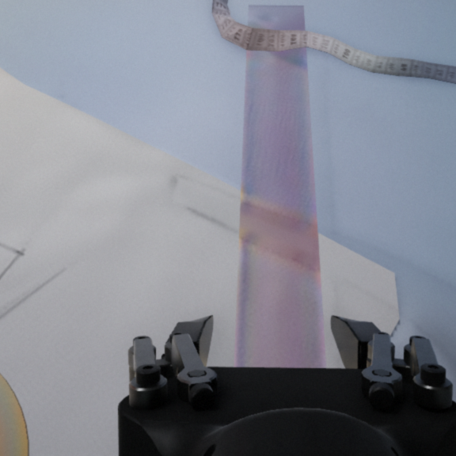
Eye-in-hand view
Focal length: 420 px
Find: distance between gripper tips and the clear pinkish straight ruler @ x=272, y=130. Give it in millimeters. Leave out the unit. 155
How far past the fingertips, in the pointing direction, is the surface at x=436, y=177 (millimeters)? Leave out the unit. 82
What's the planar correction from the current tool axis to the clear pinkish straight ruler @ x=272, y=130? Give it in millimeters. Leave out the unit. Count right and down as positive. [5, -118]
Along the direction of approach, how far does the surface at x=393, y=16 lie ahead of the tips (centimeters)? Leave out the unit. 18
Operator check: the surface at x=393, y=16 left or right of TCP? right
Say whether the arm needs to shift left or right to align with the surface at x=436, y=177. right
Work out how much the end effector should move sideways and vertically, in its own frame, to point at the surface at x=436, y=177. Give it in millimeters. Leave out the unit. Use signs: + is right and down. [123, -81]
